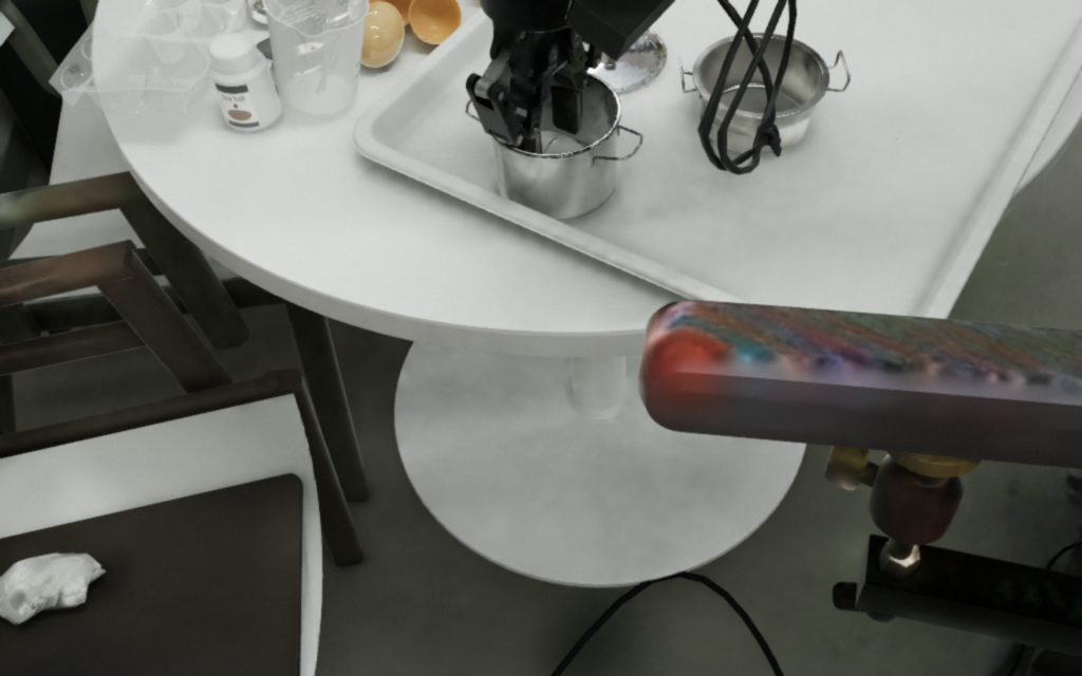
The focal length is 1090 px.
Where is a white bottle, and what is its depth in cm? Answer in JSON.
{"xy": [246, 93], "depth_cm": 85.0}
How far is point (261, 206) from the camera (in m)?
0.828
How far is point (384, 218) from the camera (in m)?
0.812
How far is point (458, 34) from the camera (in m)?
0.895
